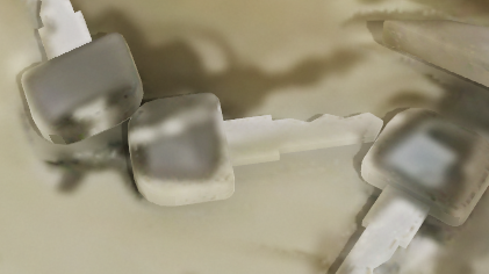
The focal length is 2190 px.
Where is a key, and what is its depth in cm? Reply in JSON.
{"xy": [189, 159], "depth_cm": 35.7}
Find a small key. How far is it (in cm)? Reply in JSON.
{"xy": [100, 101], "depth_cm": 36.0}
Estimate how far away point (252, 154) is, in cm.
35.9
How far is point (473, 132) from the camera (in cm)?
35.8
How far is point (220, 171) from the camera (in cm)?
35.6
